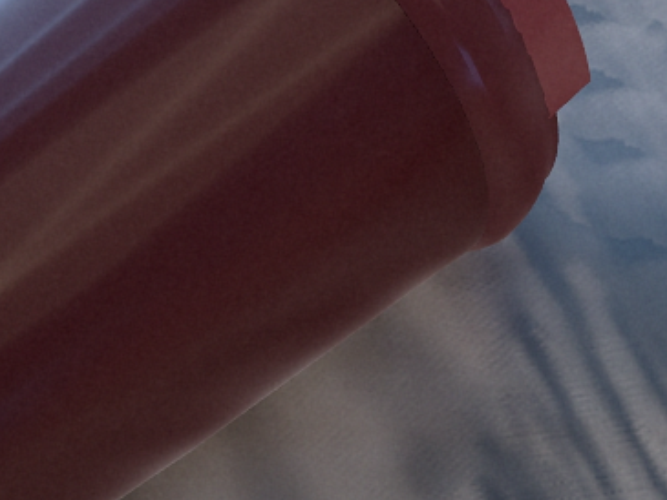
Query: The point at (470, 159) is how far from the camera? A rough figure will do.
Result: 34 centimetres.
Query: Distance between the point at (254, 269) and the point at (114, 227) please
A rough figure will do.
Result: 2 centimetres.
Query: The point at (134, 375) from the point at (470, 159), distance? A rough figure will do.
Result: 6 centimetres.
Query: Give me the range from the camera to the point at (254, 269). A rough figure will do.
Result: 33 centimetres.
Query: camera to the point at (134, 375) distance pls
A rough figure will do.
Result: 32 centimetres.
